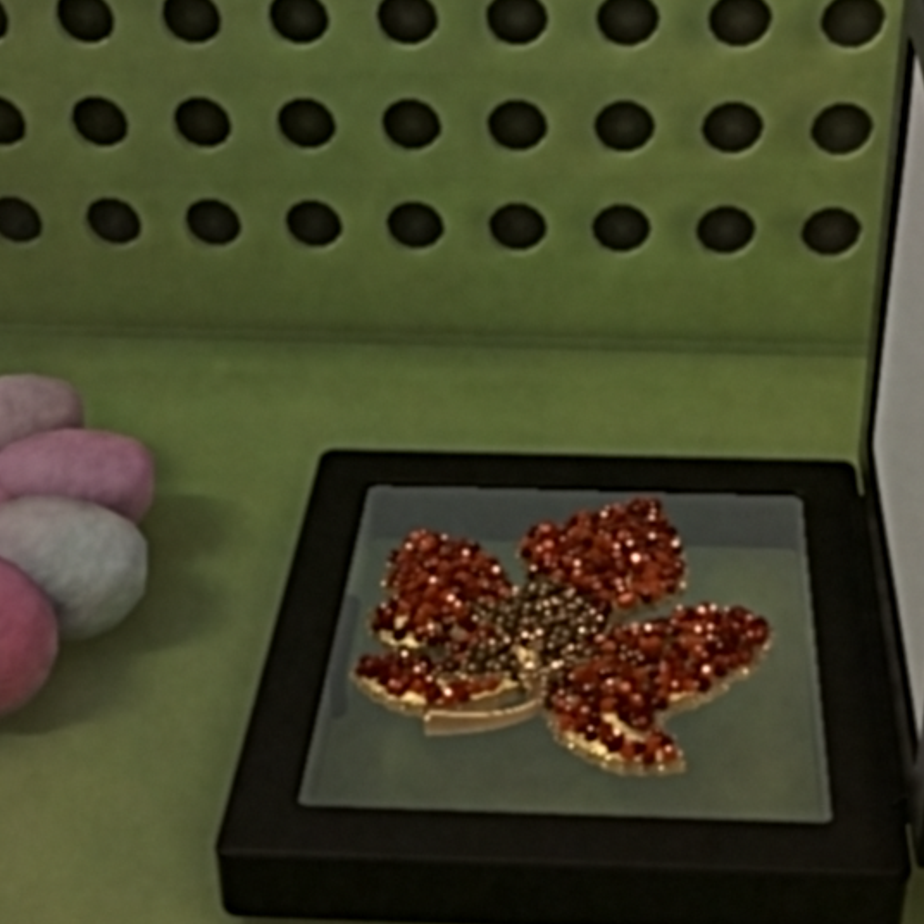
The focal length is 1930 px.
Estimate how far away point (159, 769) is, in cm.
21.3
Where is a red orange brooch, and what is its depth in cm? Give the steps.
Pixel: (559, 612)
Edge pixels: (382, 581), (759, 662)
Span in the image = sqrt((759 - 382)^2 + (662 - 581)^2) = 386 px
Real span ≈ 4.4 cm
Depth = focal length * real span / span in the image = 1930 * 4.4 / 386 = 22.0 cm
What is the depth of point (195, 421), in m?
0.271
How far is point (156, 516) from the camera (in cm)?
25.2
